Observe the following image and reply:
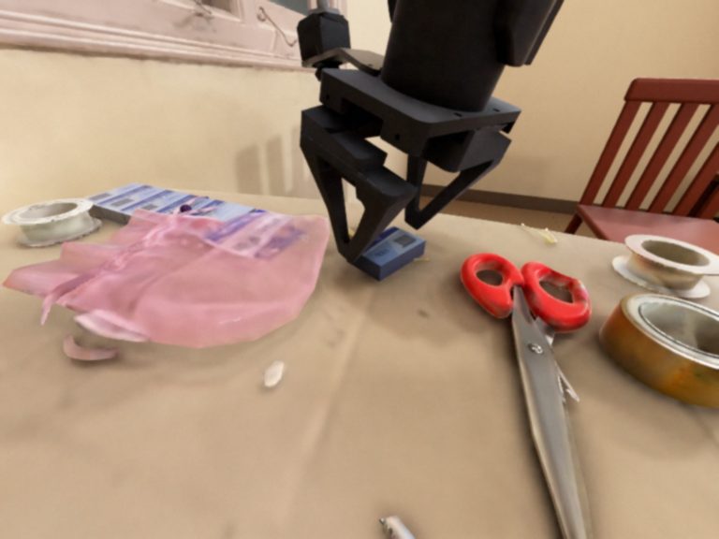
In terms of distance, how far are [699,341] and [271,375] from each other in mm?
207

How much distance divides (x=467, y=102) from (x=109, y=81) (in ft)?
1.459

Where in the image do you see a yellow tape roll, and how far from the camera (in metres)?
(689, 357), 0.115 metres

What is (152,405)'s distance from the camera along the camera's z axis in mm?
117

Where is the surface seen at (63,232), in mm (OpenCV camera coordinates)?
(-236, -29, 228)

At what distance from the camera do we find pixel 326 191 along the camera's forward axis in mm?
164

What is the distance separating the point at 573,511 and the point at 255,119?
709 mm

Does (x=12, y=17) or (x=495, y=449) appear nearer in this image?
(x=495, y=449)

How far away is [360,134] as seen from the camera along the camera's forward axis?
6.03 inches

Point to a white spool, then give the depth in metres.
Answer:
(676,266), 0.179 metres

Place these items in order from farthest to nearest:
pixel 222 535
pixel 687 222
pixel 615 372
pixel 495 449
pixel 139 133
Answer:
1. pixel 687 222
2. pixel 139 133
3. pixel 615 372
4. pixel 495 449
5. pixel 222 535

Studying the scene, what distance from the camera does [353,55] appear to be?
0.513ft

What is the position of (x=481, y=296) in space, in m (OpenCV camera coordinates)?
(0.071, 0.016, 0.167)

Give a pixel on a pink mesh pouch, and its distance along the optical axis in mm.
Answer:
(220, 261), 176 mm

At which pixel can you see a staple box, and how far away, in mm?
[104,196], 279 mm

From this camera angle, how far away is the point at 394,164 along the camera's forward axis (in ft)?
6.744

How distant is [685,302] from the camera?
5.68 inches

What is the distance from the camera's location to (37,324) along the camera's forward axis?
0.154 meters

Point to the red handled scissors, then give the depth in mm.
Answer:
(543, 378), 123 mm

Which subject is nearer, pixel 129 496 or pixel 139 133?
pixel 129 496

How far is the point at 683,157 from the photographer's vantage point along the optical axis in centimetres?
101.6

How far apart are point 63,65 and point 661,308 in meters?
0.554
